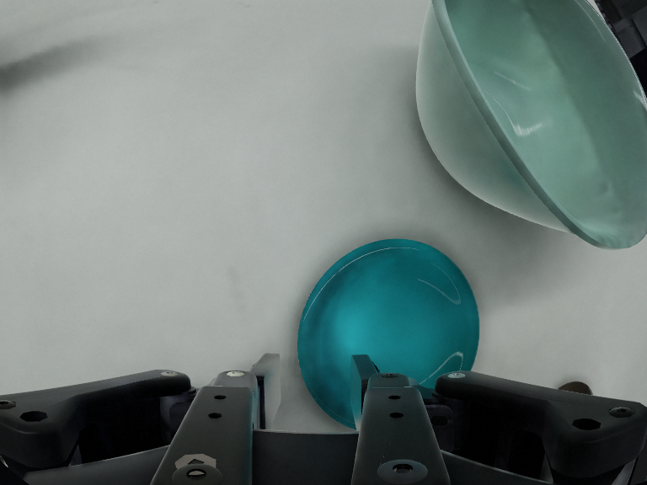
**Question:** Estimate, in the real 3D scene, the distance from the point at (231, 361) to the point at (566, 429).
A) 0.226m
B) 0.139m
**Answer:** B

**Question:** i need the depth for the point at (61, 111)
A) 0.136m
B) 0.261m
**Answer:** A

**Question:** what is distance of the point at (400, 44) to the camera
A) 0.608m
B) 0.186m
C) 0.336m
**Answer:** B

**Question:** distance from camera to the point at (162, 285)?
A) 0.077m
B) 0.144m
**Answer:** B

**Question:** Tell me how far into the scene the point at (57, 294) sits, measured from the camera.
A) 0.130m
B) 0.065m
**Answer:** A

**Question:** Distance of the point at (231, 361) from the lens?
A) 0.090m
B) 0.243m
C) 0.148m
**Answer:** C

